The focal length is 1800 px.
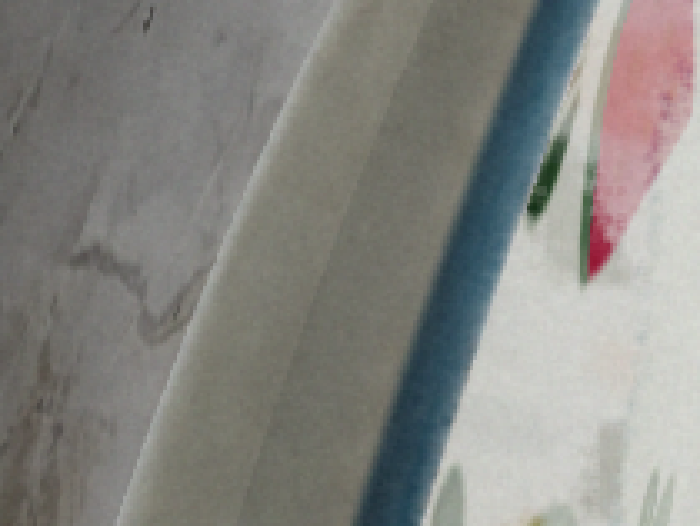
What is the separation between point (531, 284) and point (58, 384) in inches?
5.49

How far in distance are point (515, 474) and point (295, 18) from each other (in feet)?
0.606

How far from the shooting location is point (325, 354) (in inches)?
2.46

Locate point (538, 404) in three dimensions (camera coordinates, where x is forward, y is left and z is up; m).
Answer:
(0.137, -0.014, -0.011)

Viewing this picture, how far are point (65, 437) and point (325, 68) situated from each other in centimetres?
19.9

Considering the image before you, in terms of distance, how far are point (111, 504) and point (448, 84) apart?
0.236 metres

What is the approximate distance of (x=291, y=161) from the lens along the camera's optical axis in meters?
0.071

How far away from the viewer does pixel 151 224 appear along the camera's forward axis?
0.273 meters

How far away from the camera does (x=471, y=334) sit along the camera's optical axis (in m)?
0.062

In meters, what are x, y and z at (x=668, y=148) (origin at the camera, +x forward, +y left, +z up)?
(0.165, -0.028, 0.010)

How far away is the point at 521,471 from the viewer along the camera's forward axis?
13.6cm

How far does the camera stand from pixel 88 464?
10.94 inches

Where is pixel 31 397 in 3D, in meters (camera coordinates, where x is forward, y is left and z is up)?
(0.249, 0.044, -0.019)

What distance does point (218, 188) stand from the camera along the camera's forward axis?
0.296 meters

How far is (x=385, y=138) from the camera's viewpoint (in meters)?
0.067

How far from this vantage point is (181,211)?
0.929 feet
